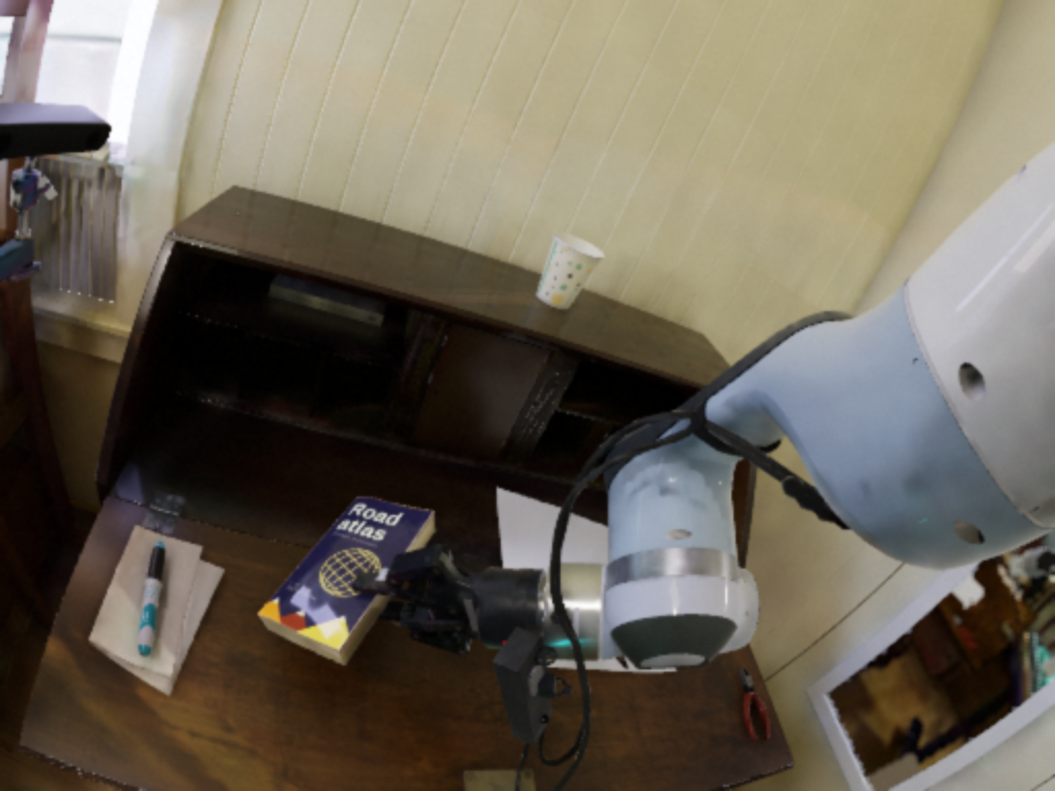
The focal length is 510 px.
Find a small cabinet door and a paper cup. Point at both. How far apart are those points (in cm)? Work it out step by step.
Small cabinet door: at (456, 417), depth ~ 80.2 cm
Paper cup: at (573, 266), depth ~ 78.7 cm
Difference across the image ~ 29.9 cm
Depth difference = 80.2 - 78.7 = 1.5 cm
Total distance = sqrt(difference across the image**2 + depth difference**2) = sqrt(29.9**2 + 1.5**2) = 29.9 cm
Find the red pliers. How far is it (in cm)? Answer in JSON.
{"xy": [746, 705], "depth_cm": 61.6}
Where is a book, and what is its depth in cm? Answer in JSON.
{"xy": [353, 540], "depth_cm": 50.2}
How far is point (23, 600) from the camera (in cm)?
73.0
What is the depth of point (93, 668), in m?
0.332
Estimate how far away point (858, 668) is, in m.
0.868
